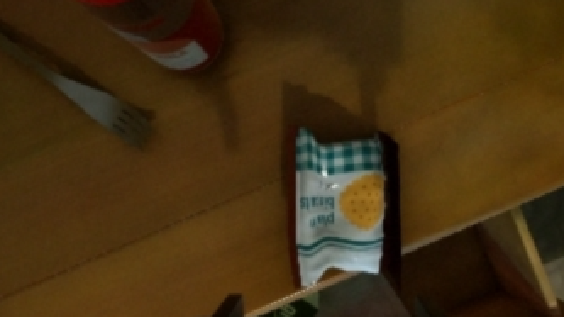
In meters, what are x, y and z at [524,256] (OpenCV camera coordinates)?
(0.269, 0.108, 0.380)

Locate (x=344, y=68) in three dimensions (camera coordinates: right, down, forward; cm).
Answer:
(4.7, -6.1, 27.2)

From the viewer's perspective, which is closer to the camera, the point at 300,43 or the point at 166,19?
the point at 166,19

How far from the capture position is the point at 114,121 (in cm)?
28.2

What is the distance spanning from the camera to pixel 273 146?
0.274m

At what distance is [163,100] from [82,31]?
0.231 feet

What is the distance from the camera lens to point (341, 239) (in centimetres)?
23.8

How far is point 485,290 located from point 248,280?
38.7cm

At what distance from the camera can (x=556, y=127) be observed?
25.5 cm

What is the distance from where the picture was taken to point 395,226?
251 mm

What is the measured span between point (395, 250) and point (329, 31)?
0.519ft

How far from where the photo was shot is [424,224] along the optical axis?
0.856 feet

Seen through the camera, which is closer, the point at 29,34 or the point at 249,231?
the point at 249,231

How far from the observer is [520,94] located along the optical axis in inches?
10.20

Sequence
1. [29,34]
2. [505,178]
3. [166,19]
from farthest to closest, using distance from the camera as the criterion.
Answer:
[29,34] > [505,178] > [166,19]

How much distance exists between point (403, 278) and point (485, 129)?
0.993ft

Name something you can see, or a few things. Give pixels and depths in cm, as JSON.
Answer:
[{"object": "plastic wrapper", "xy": [356, 195], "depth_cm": 24.1}, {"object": "fork", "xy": [92, 97], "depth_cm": 28.1}, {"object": "red lidded jar", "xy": [193, 29], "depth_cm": 22.7}]

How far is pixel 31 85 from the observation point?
29.1cm
